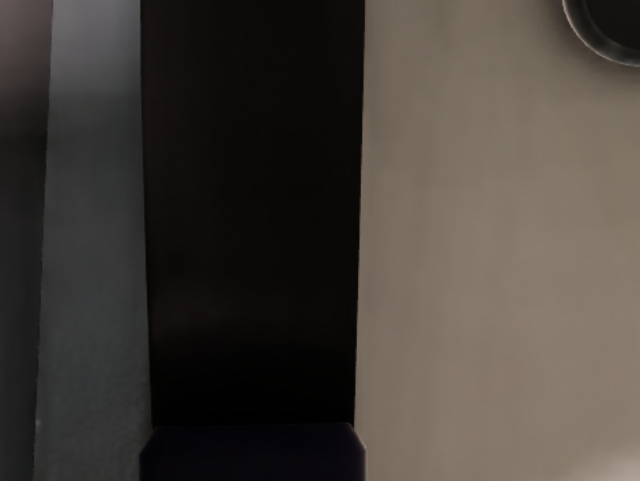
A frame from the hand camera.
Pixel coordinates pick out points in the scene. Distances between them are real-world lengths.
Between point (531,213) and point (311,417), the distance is 8.3 centimetres.
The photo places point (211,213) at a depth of 10.1 centimetres.
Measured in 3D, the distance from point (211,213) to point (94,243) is 5.2 centimetres.
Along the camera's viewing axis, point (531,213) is 17.8 centimetres out.
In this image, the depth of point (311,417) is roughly 10.2 centimetres.
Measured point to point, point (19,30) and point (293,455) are 6.5 centimetres apart.
